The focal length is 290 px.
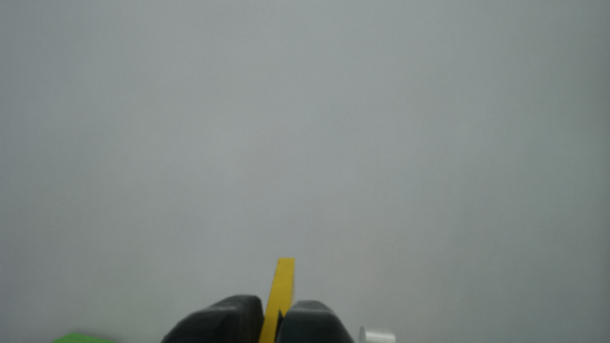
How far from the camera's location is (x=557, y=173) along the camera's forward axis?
2.278 feet

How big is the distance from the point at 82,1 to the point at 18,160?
408mm

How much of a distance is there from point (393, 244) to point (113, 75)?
76.0cm

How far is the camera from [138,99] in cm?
68.6

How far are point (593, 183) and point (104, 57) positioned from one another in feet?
3.938

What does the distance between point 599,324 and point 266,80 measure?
93.5 centimetres

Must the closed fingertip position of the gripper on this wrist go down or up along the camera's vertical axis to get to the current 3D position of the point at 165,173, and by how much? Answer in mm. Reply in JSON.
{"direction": "up", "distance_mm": 28}

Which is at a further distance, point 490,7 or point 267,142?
point 490,7

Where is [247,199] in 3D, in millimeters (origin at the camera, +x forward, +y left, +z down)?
(663, 131, 64)

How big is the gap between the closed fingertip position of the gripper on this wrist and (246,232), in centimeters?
60.3

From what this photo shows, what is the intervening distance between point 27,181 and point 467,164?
100.4 cm

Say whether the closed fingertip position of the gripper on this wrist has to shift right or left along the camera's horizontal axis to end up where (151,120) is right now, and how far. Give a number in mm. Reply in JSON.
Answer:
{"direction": "left", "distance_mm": 351}

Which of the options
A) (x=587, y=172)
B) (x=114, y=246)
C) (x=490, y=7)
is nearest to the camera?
(x=114, y=246)

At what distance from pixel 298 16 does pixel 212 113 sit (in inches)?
12.79

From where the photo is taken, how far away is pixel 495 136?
2.304 feet

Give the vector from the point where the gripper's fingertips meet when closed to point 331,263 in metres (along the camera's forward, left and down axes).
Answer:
(0.578, -0.065, 0.170)

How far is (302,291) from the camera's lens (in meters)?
0.639

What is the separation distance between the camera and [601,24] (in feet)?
2.471

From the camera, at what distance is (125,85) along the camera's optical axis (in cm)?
69.0

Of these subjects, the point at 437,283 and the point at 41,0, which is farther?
the point at 41,0

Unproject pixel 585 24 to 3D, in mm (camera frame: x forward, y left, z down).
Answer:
(752, -721, -378)

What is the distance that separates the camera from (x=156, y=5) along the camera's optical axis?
28.37 inches

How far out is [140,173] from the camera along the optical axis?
663mm

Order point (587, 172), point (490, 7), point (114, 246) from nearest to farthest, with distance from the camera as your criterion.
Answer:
point (114, 246), point (587, 172), point (490, 7)

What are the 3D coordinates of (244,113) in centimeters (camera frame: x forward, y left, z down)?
(69.0, 14.3, -13.6)

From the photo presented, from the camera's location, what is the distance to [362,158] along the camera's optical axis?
68.4 cm
